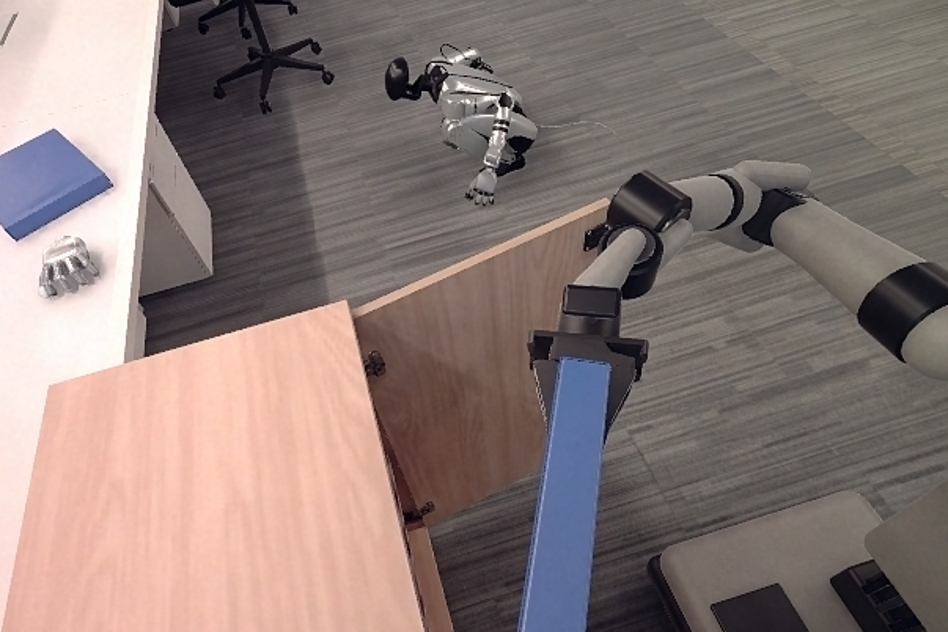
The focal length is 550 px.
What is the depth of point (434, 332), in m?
0.868
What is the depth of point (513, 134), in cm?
214.0
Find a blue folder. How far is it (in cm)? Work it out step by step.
Position in the image: (576, 502)
Endpoints: (530, 546), (592, 552)
Apparent size = √((592 - 530)² + (552 - 546)²) = 62 px
Real size ≈ 3.7 cm
Depth = focal length · real size / apparent size = 550 · 3.7 / 62 = 32.8 cm
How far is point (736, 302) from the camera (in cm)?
176.7
